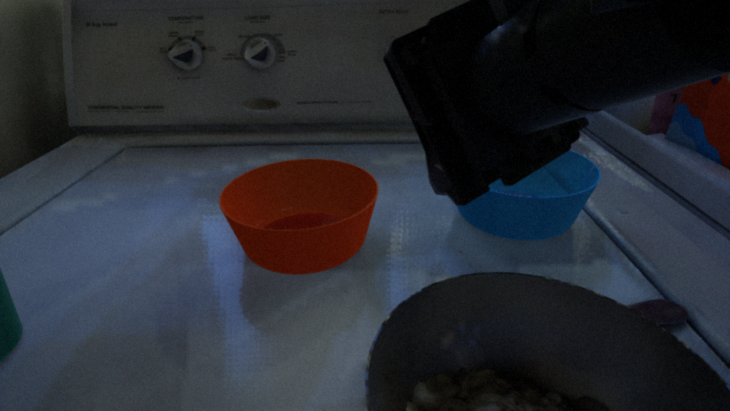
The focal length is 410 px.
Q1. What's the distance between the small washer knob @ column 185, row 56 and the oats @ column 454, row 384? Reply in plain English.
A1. approx 0.502 m

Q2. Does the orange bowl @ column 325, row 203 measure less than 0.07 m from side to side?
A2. no

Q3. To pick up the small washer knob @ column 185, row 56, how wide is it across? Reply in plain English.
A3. 0.039 m, roughly.

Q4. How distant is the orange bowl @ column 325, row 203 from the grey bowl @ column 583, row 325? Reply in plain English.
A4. It comes to 0.238 m.

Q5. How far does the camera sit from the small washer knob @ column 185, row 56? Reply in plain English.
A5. 0.516 m from the camera.

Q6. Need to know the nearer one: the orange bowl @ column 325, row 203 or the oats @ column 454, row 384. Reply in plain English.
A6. Pretty sure it's the oats.

